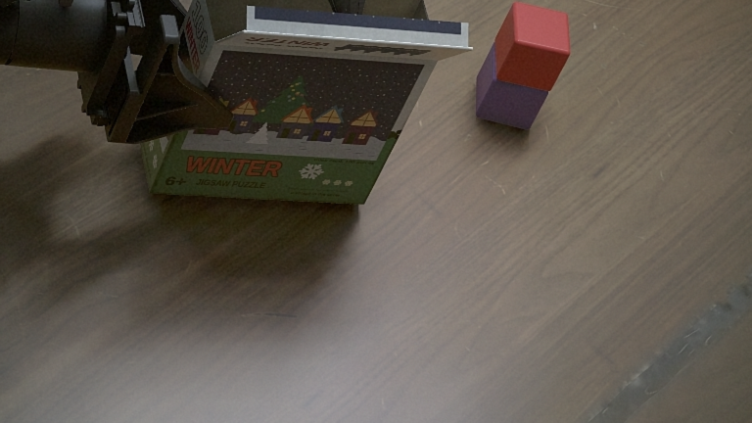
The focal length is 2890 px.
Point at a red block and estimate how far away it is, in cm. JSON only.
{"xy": [541, 51], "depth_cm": 199.9}
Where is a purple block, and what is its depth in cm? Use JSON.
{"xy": [493, 107], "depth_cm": 204.2}
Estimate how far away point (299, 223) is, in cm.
193.5
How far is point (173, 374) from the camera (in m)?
1.820
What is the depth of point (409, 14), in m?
1.888
